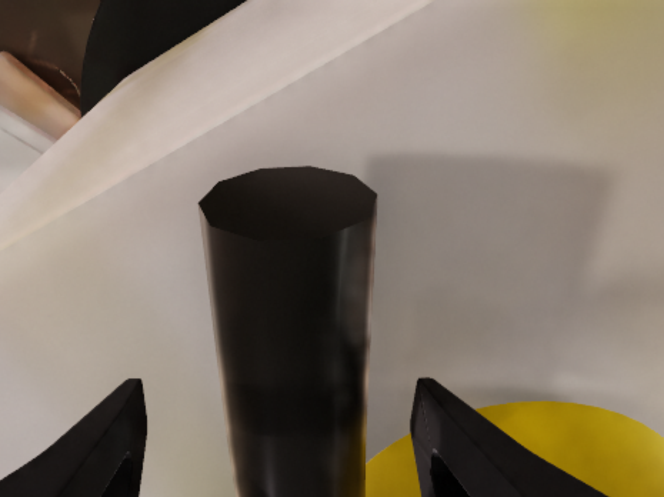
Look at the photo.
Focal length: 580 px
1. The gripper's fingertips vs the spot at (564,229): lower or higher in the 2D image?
Lower.
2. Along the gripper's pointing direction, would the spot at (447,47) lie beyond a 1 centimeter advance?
Yes.
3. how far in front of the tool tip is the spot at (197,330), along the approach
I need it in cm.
2.6
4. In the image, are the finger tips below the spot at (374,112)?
Yes.
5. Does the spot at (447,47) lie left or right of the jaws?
right
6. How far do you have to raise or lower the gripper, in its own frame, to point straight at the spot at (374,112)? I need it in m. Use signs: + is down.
-0.054
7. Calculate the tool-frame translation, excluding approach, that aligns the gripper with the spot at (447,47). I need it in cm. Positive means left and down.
-3.2, -6.6
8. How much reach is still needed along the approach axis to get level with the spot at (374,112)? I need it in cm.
2.6
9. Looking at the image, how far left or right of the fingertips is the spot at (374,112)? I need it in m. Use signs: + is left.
-0.019
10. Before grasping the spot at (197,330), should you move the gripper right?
No.
